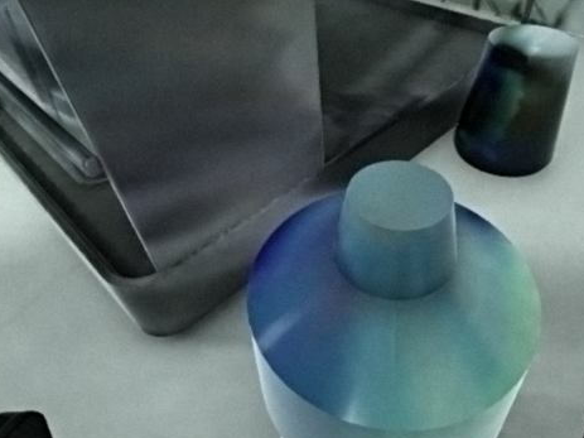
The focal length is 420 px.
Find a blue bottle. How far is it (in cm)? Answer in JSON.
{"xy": [381, 342], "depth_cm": 7.1}
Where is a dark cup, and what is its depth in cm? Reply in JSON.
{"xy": [537, 59], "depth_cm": 25.3}
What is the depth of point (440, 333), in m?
0.072
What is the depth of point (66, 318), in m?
0.222
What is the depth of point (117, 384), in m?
0.197
